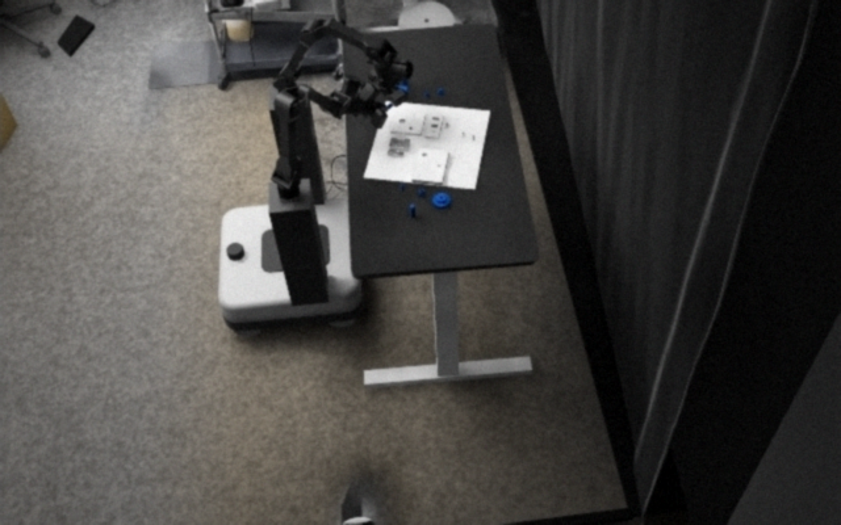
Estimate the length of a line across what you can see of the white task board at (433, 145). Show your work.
Actual size ≈ 38.2 cm
Endpoints: (374, 139), (482, 150)
Size in pixels = sqrt((482 - 374)^2 + (150 - 139)^2) = 109 px
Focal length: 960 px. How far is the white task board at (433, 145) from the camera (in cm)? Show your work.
Depth = focal length * actual size / size in pixels = 960 * 38.2 / 109 = 336.4 cm
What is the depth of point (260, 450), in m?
3.53
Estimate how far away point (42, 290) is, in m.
4.03
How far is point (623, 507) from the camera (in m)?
3.35
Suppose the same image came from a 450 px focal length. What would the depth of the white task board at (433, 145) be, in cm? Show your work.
Depth = focal length * actual size / size in pixels = 450 * 38.2 / 109 = 157.7 cm
